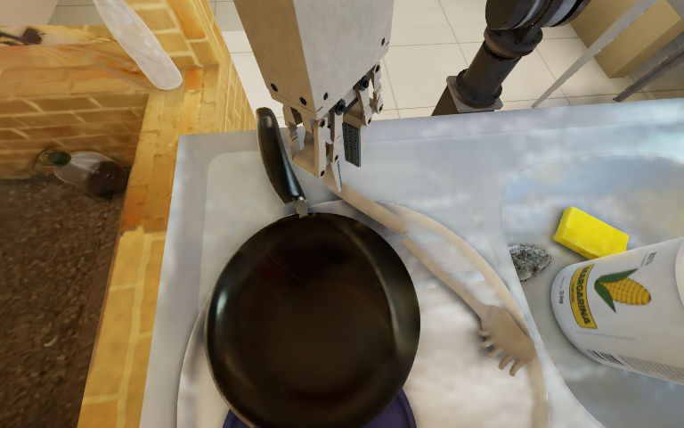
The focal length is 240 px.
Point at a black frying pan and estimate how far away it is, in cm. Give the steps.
Position in the image: (300, 335)
Edge pixels: (229, 260), (419, 307)
Size in the image = √((419 − 229)² + (307 − 260)²) = 196 px
Actual size ≈ 20.1 cm
Depth = focal length × actual size ÷ size in the image = 240 × 20.1 ÷ 196 = 24.6 cm
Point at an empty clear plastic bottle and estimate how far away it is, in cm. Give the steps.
Position in the image: (142, 49)
Edge pixels: (125, 51), (150, 31)
Size in the image = √((150 − 125)² + (51 − 31)²) = 32 px
Actual size ≈ 9.0 cm
Depth = focal length × actual size ÷ size in the image = 240 × 9.0 ÷ 32 = 67.5 cm
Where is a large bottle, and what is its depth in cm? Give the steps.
Position in the image: (77, 169)
Edge pixels: (75, 185), (91, 151)
Size in the image = √((91 − 75)² + (185 − 151)²) = 38 px
Actual size ≈ 15.5 cm
Depth = focal length × actual size ÷ size in the image = 240 × 15.5 ÷ 38 = 97.9 cm
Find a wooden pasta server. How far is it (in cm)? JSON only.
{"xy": [495, 333], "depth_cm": 26.0}
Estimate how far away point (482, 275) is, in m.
0.289
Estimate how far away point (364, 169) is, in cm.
33.4
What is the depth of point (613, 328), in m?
0.309
